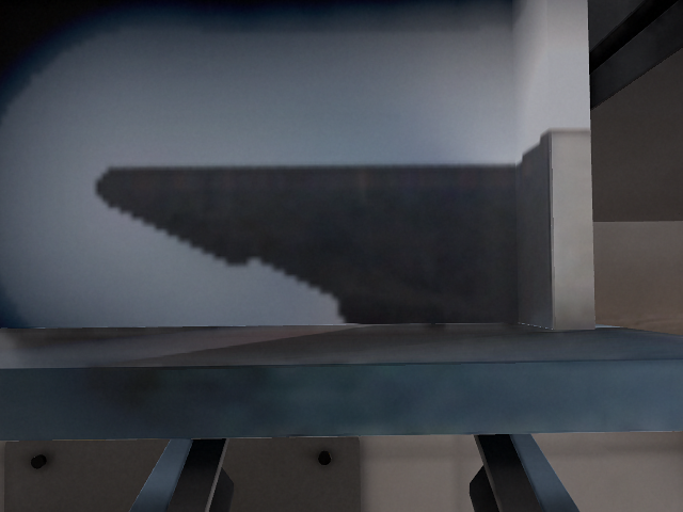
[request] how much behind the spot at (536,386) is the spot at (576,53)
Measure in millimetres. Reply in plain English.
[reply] The spot at (576,53) is 116 mm farther back.
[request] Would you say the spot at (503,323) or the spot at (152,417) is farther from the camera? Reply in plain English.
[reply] Probably the spot at (503,323).
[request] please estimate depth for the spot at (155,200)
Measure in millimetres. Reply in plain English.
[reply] 331 mm or so.
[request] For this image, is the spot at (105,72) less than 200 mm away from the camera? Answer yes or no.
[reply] No.
